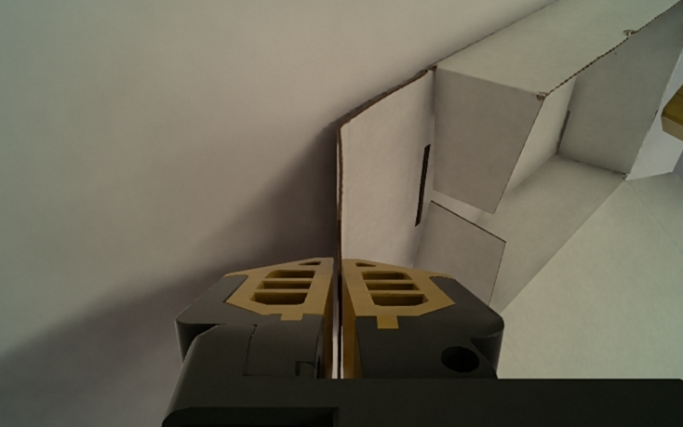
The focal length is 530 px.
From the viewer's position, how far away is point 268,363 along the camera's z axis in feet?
0.24

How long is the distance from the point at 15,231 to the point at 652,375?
0.26m

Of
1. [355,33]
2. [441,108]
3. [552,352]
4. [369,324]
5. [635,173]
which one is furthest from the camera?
[635,173]

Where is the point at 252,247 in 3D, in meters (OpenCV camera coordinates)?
(-0.025, 0.010, 0.152)

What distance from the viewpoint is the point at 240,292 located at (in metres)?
0.11

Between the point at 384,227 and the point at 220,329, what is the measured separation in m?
0.12

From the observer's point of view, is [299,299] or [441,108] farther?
[441,108]

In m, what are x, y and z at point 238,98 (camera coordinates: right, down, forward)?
(-0.024, -0.027, 0.124)

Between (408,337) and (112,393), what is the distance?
3.57 inches

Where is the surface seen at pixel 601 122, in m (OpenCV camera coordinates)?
(0.138, -0.049, 0.286)

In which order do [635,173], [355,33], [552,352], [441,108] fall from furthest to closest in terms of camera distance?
[635,173], [552,352], [441,108], [355,33]

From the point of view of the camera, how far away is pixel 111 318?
12.6cm

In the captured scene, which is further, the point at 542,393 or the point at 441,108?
the point at 441,108

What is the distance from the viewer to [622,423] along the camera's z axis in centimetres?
6.6

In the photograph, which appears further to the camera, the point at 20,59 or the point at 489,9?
the point at 489,9

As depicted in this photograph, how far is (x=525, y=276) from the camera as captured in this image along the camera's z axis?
23.7 centimetres

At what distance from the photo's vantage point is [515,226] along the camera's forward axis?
262 mm

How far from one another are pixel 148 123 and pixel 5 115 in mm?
27

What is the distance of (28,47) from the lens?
8.7 cm

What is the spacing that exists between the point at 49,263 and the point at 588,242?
0.776 ft

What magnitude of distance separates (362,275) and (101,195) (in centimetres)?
6.1

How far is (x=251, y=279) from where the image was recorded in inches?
4.76

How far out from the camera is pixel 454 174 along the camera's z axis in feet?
0.62
